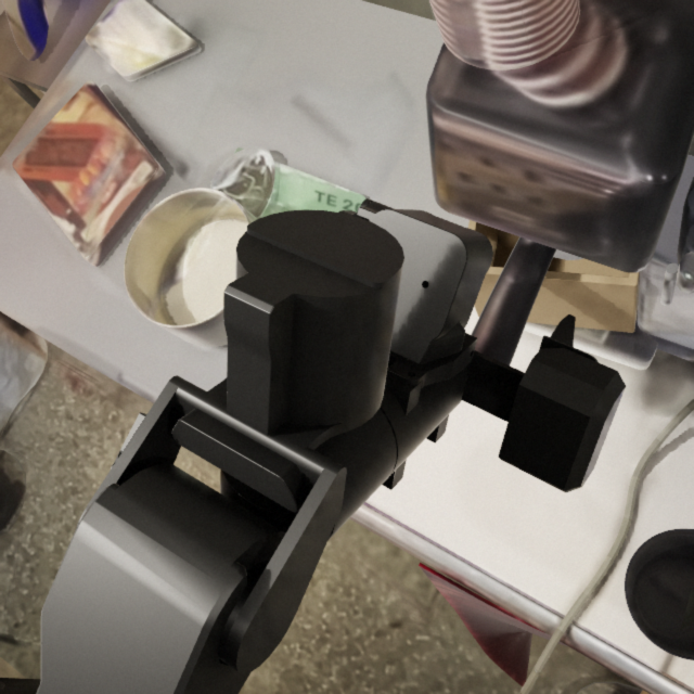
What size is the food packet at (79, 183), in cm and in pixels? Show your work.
Physical size ≈ 16.2 cm
Edge pixels: (46, 210), (138, 138)
Size in pixels = √((138 - 46)² + (210 - 138)²) = 117 px
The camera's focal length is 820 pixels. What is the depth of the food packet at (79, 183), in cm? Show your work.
Depth = focal length · physical size / size in pixels = 820 · 16.2 / 117 = 113.5 cm
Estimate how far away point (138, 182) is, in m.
1.10
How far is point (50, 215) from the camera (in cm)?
113.1
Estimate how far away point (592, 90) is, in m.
0.46
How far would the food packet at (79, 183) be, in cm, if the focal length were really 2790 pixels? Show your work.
Depth = focal length · physical size / size in pixels = 2790 · 16.2 / 117 = 386.3 cm
